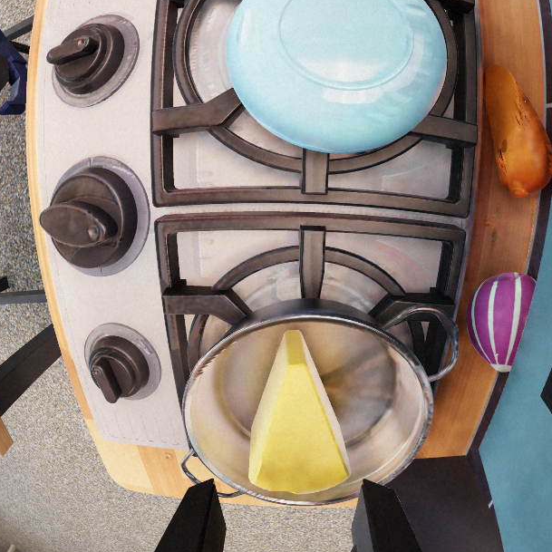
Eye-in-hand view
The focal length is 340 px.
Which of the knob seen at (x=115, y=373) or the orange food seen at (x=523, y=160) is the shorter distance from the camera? the orange food
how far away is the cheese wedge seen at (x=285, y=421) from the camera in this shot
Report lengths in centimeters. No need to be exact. Estimated at 11 centimetres.
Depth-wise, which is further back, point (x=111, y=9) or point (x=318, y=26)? It's point (x=111, y=9).
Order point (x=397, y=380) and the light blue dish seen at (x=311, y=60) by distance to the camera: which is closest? Looks like the light blue dish seen at (x=311, y=60).
